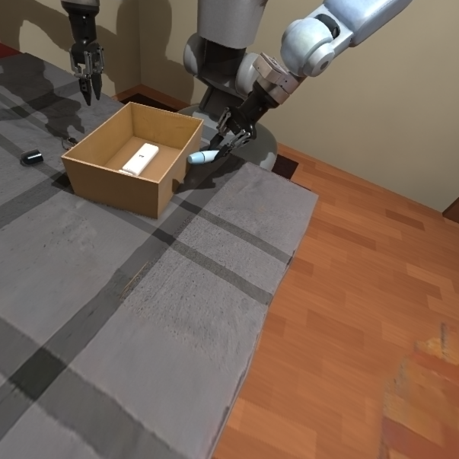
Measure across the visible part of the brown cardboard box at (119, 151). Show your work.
Physical size ≈ 26.6 cm
Edge pixels: (81, 140), (187, 171)
Apparent size = sqrt((187 - 81)^2 + (171 - 140)^2) = 110 px
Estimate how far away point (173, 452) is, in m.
0.395
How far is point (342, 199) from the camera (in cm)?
163.5
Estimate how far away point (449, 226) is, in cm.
166.4
